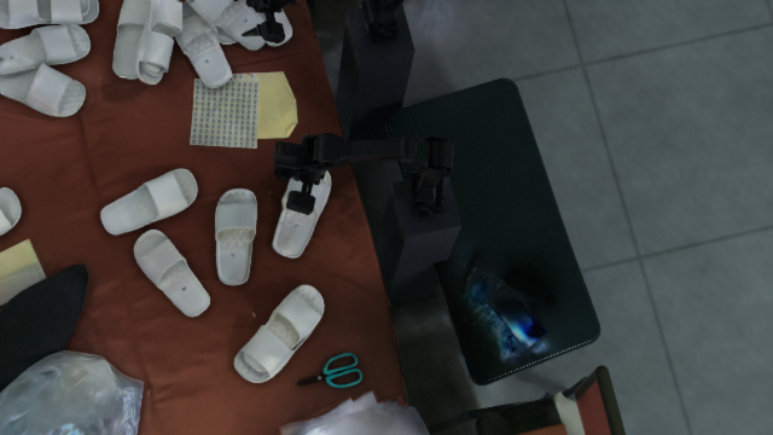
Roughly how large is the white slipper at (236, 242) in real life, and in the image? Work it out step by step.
Real size ~ 23.6 cm
Edges: (236, 188), (236, 284)
Apparent size = 284 - 188 = 96 px
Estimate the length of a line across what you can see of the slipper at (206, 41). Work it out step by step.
Real size ~ 9.2 cm
Edges: (186, 55), (217, 34)
Apparent size = sqrt((217 - 186)**2 + (55 - 34)**2) = 37 px
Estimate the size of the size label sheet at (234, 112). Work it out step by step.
Real size ~ 15.8 cm
Edges: (193, 111), (258, 114)
Apparent size = sqrt((258 - 193)**2 + (114 - 111)**2) = 65 px
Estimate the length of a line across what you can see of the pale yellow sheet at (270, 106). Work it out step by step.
Real size ~ 18.0 cm
Edges: (256, 72), (284, 137)
Apparent size = sqrt((284 - 256)**2 + (137 - 72)**2) = 71 px
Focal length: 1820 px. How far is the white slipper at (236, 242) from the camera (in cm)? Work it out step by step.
Depth = focal length * real size / apparent size = 1820 * 23.6 / 96 = 447.4 cm
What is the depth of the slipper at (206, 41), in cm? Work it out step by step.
Depth = focal length * real size / apparent size = 1820 * 9.2 / 37 = 452.5 cm
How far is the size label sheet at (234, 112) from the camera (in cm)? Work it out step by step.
Depth = focal length * real size / apparent size = 1820 * 15.8 / 65 = 442.4 cm
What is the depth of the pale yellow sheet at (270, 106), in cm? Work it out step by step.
Depth = focal length * real size / apparent size = 1820 * 18.0 / 71 = 461.4 cm
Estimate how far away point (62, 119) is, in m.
4.421
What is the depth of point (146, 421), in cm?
424.1
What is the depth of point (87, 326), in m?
4.290
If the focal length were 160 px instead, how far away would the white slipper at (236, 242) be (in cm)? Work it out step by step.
Depth = focal length * real size / apparent size = 160 * 23.6 / 96 = 39.3 cm
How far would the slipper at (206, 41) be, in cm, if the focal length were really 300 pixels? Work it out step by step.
Depth = focal length * real size / apparent size = 300 * 9.2 / 37 = 74.6 cm
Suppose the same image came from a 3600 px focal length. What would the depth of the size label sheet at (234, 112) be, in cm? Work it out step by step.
Depth = focal length * real size / apparent size = 3600 * 15.8 / 65 = 875.1 cm
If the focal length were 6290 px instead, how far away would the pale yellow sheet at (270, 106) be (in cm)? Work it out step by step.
Depth = focal length * real size / apparent size = 6290 * 18.0 / 71 = 1594.6 cm
